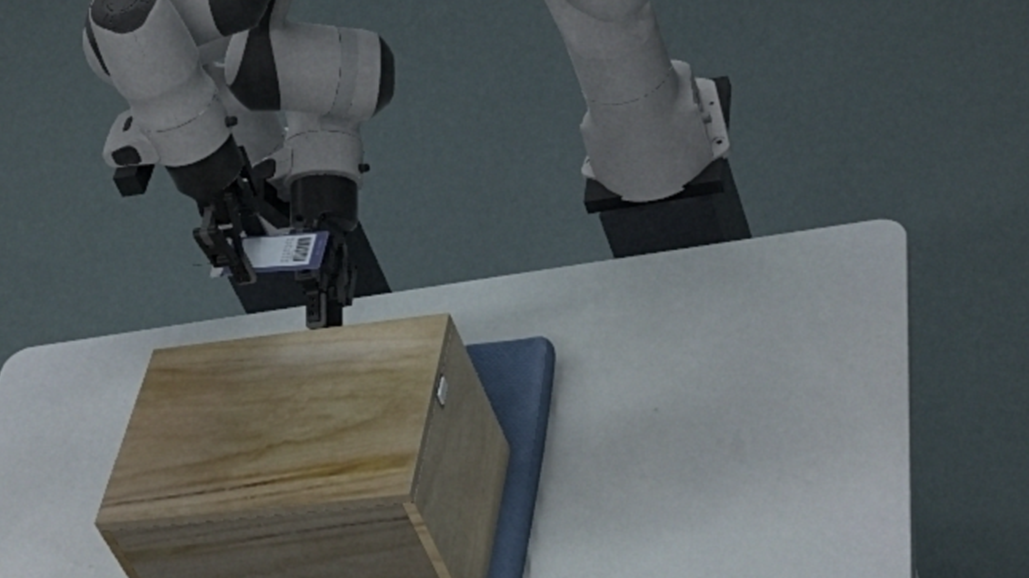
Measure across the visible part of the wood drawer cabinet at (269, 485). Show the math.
Real size ~ 43.0 cm
Edge pixels: (103, 497), (506, 468)
Size in the image = sqrt((506 - 103)**2 + (497 - 468)**2) = 404 px
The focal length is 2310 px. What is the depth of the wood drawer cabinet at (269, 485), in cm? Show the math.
Distance from the camera = focal length * real size / size in the image = 2310 * 43.0 / 404 = 245.9 cm
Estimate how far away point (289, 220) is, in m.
2.594
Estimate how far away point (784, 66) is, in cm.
412.2
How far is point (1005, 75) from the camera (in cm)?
389.6
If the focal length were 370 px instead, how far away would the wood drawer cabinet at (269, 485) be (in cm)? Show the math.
Distance from the camera = focal length * real size / size in the image = 370 * 43.0 / 404 = 39.4 cm
